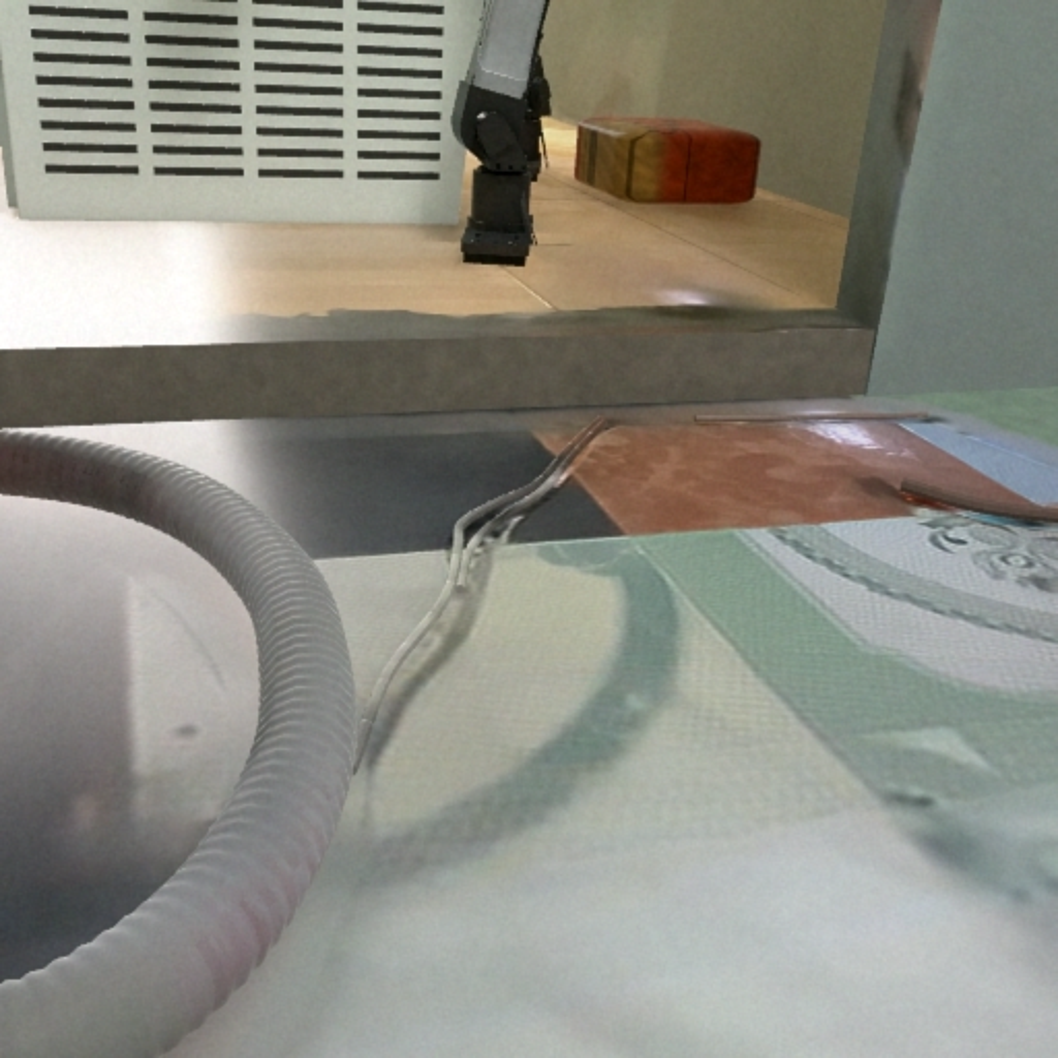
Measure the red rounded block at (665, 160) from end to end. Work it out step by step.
True size ≈ 26.3 cm
Endpoints: (574, 158), (758, 164)
Apparent size = √((758 - 574)² + (164 - 158)²) = 184 px
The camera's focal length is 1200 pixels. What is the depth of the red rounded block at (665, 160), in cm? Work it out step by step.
Distance = focal length · true size / apparent size = 1200 · 26.3 / 184 = 171.5 cm
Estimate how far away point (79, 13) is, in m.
1.217
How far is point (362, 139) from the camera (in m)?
1.343
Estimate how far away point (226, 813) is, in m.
0.426
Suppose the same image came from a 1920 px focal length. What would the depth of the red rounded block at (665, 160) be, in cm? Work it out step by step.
Distance = focal length · true size / apparent size = 1920 · 26.3 / 184 = 274.4 cm
